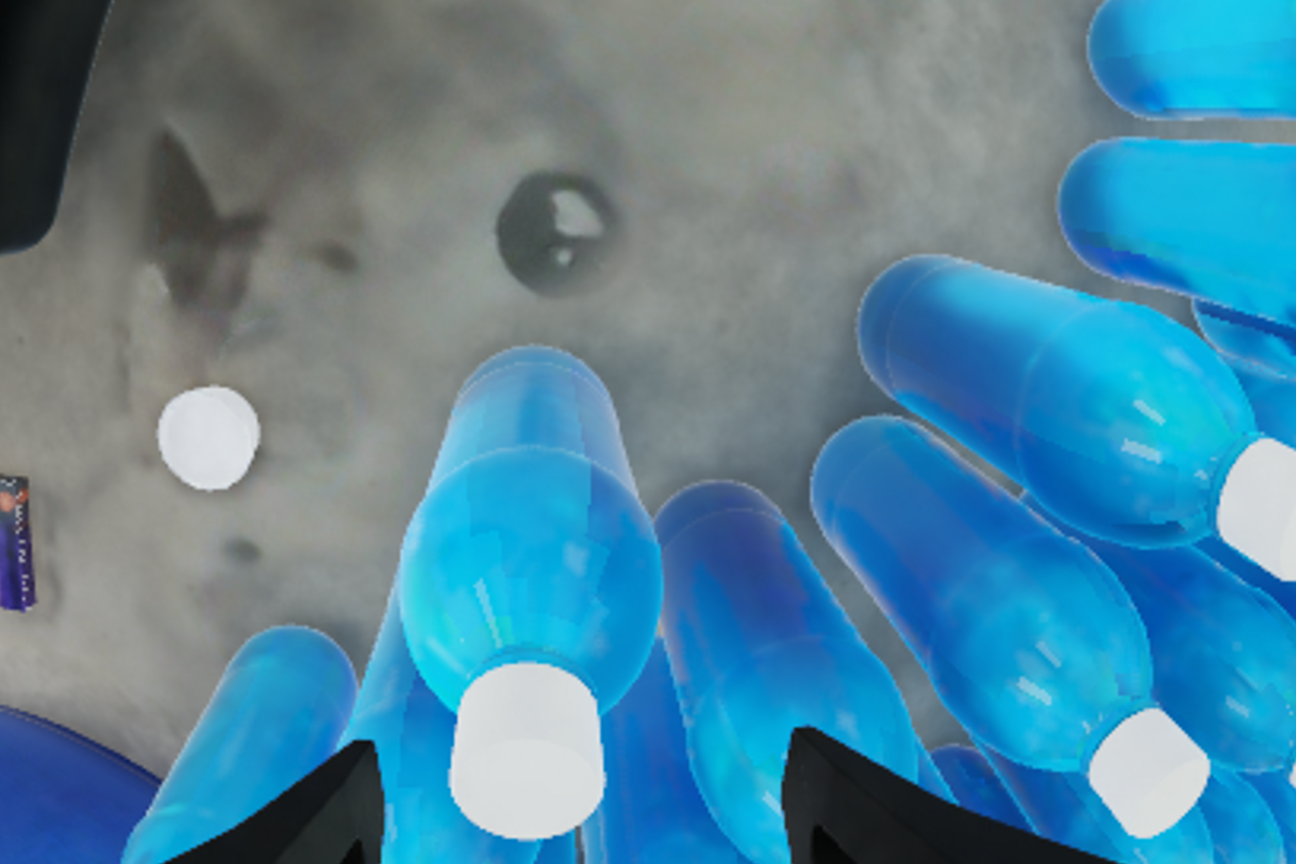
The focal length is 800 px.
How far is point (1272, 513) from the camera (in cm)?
13.2
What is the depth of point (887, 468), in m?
0.325
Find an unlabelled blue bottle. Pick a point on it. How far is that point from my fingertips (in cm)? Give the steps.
Where the fingertips would meet: pixel (585, 773), depth ≈ 10.4 cm
Unlabelled blue bottle: pixel (525, 554), depth ≈ 18.5 cm
Ahead = object depth − fingertip depth = 18.5 − 10.4 = 8.1 cm
Right of the fingertips ≈ -0.9 cm
Down from the fingertips ≈ -1.7 cm
Total distance = √(ahead² + right² + down²) = √(8.1² + (-0.9)² + (-1.7)²) = 8.3 cm
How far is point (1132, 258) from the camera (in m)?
0.300
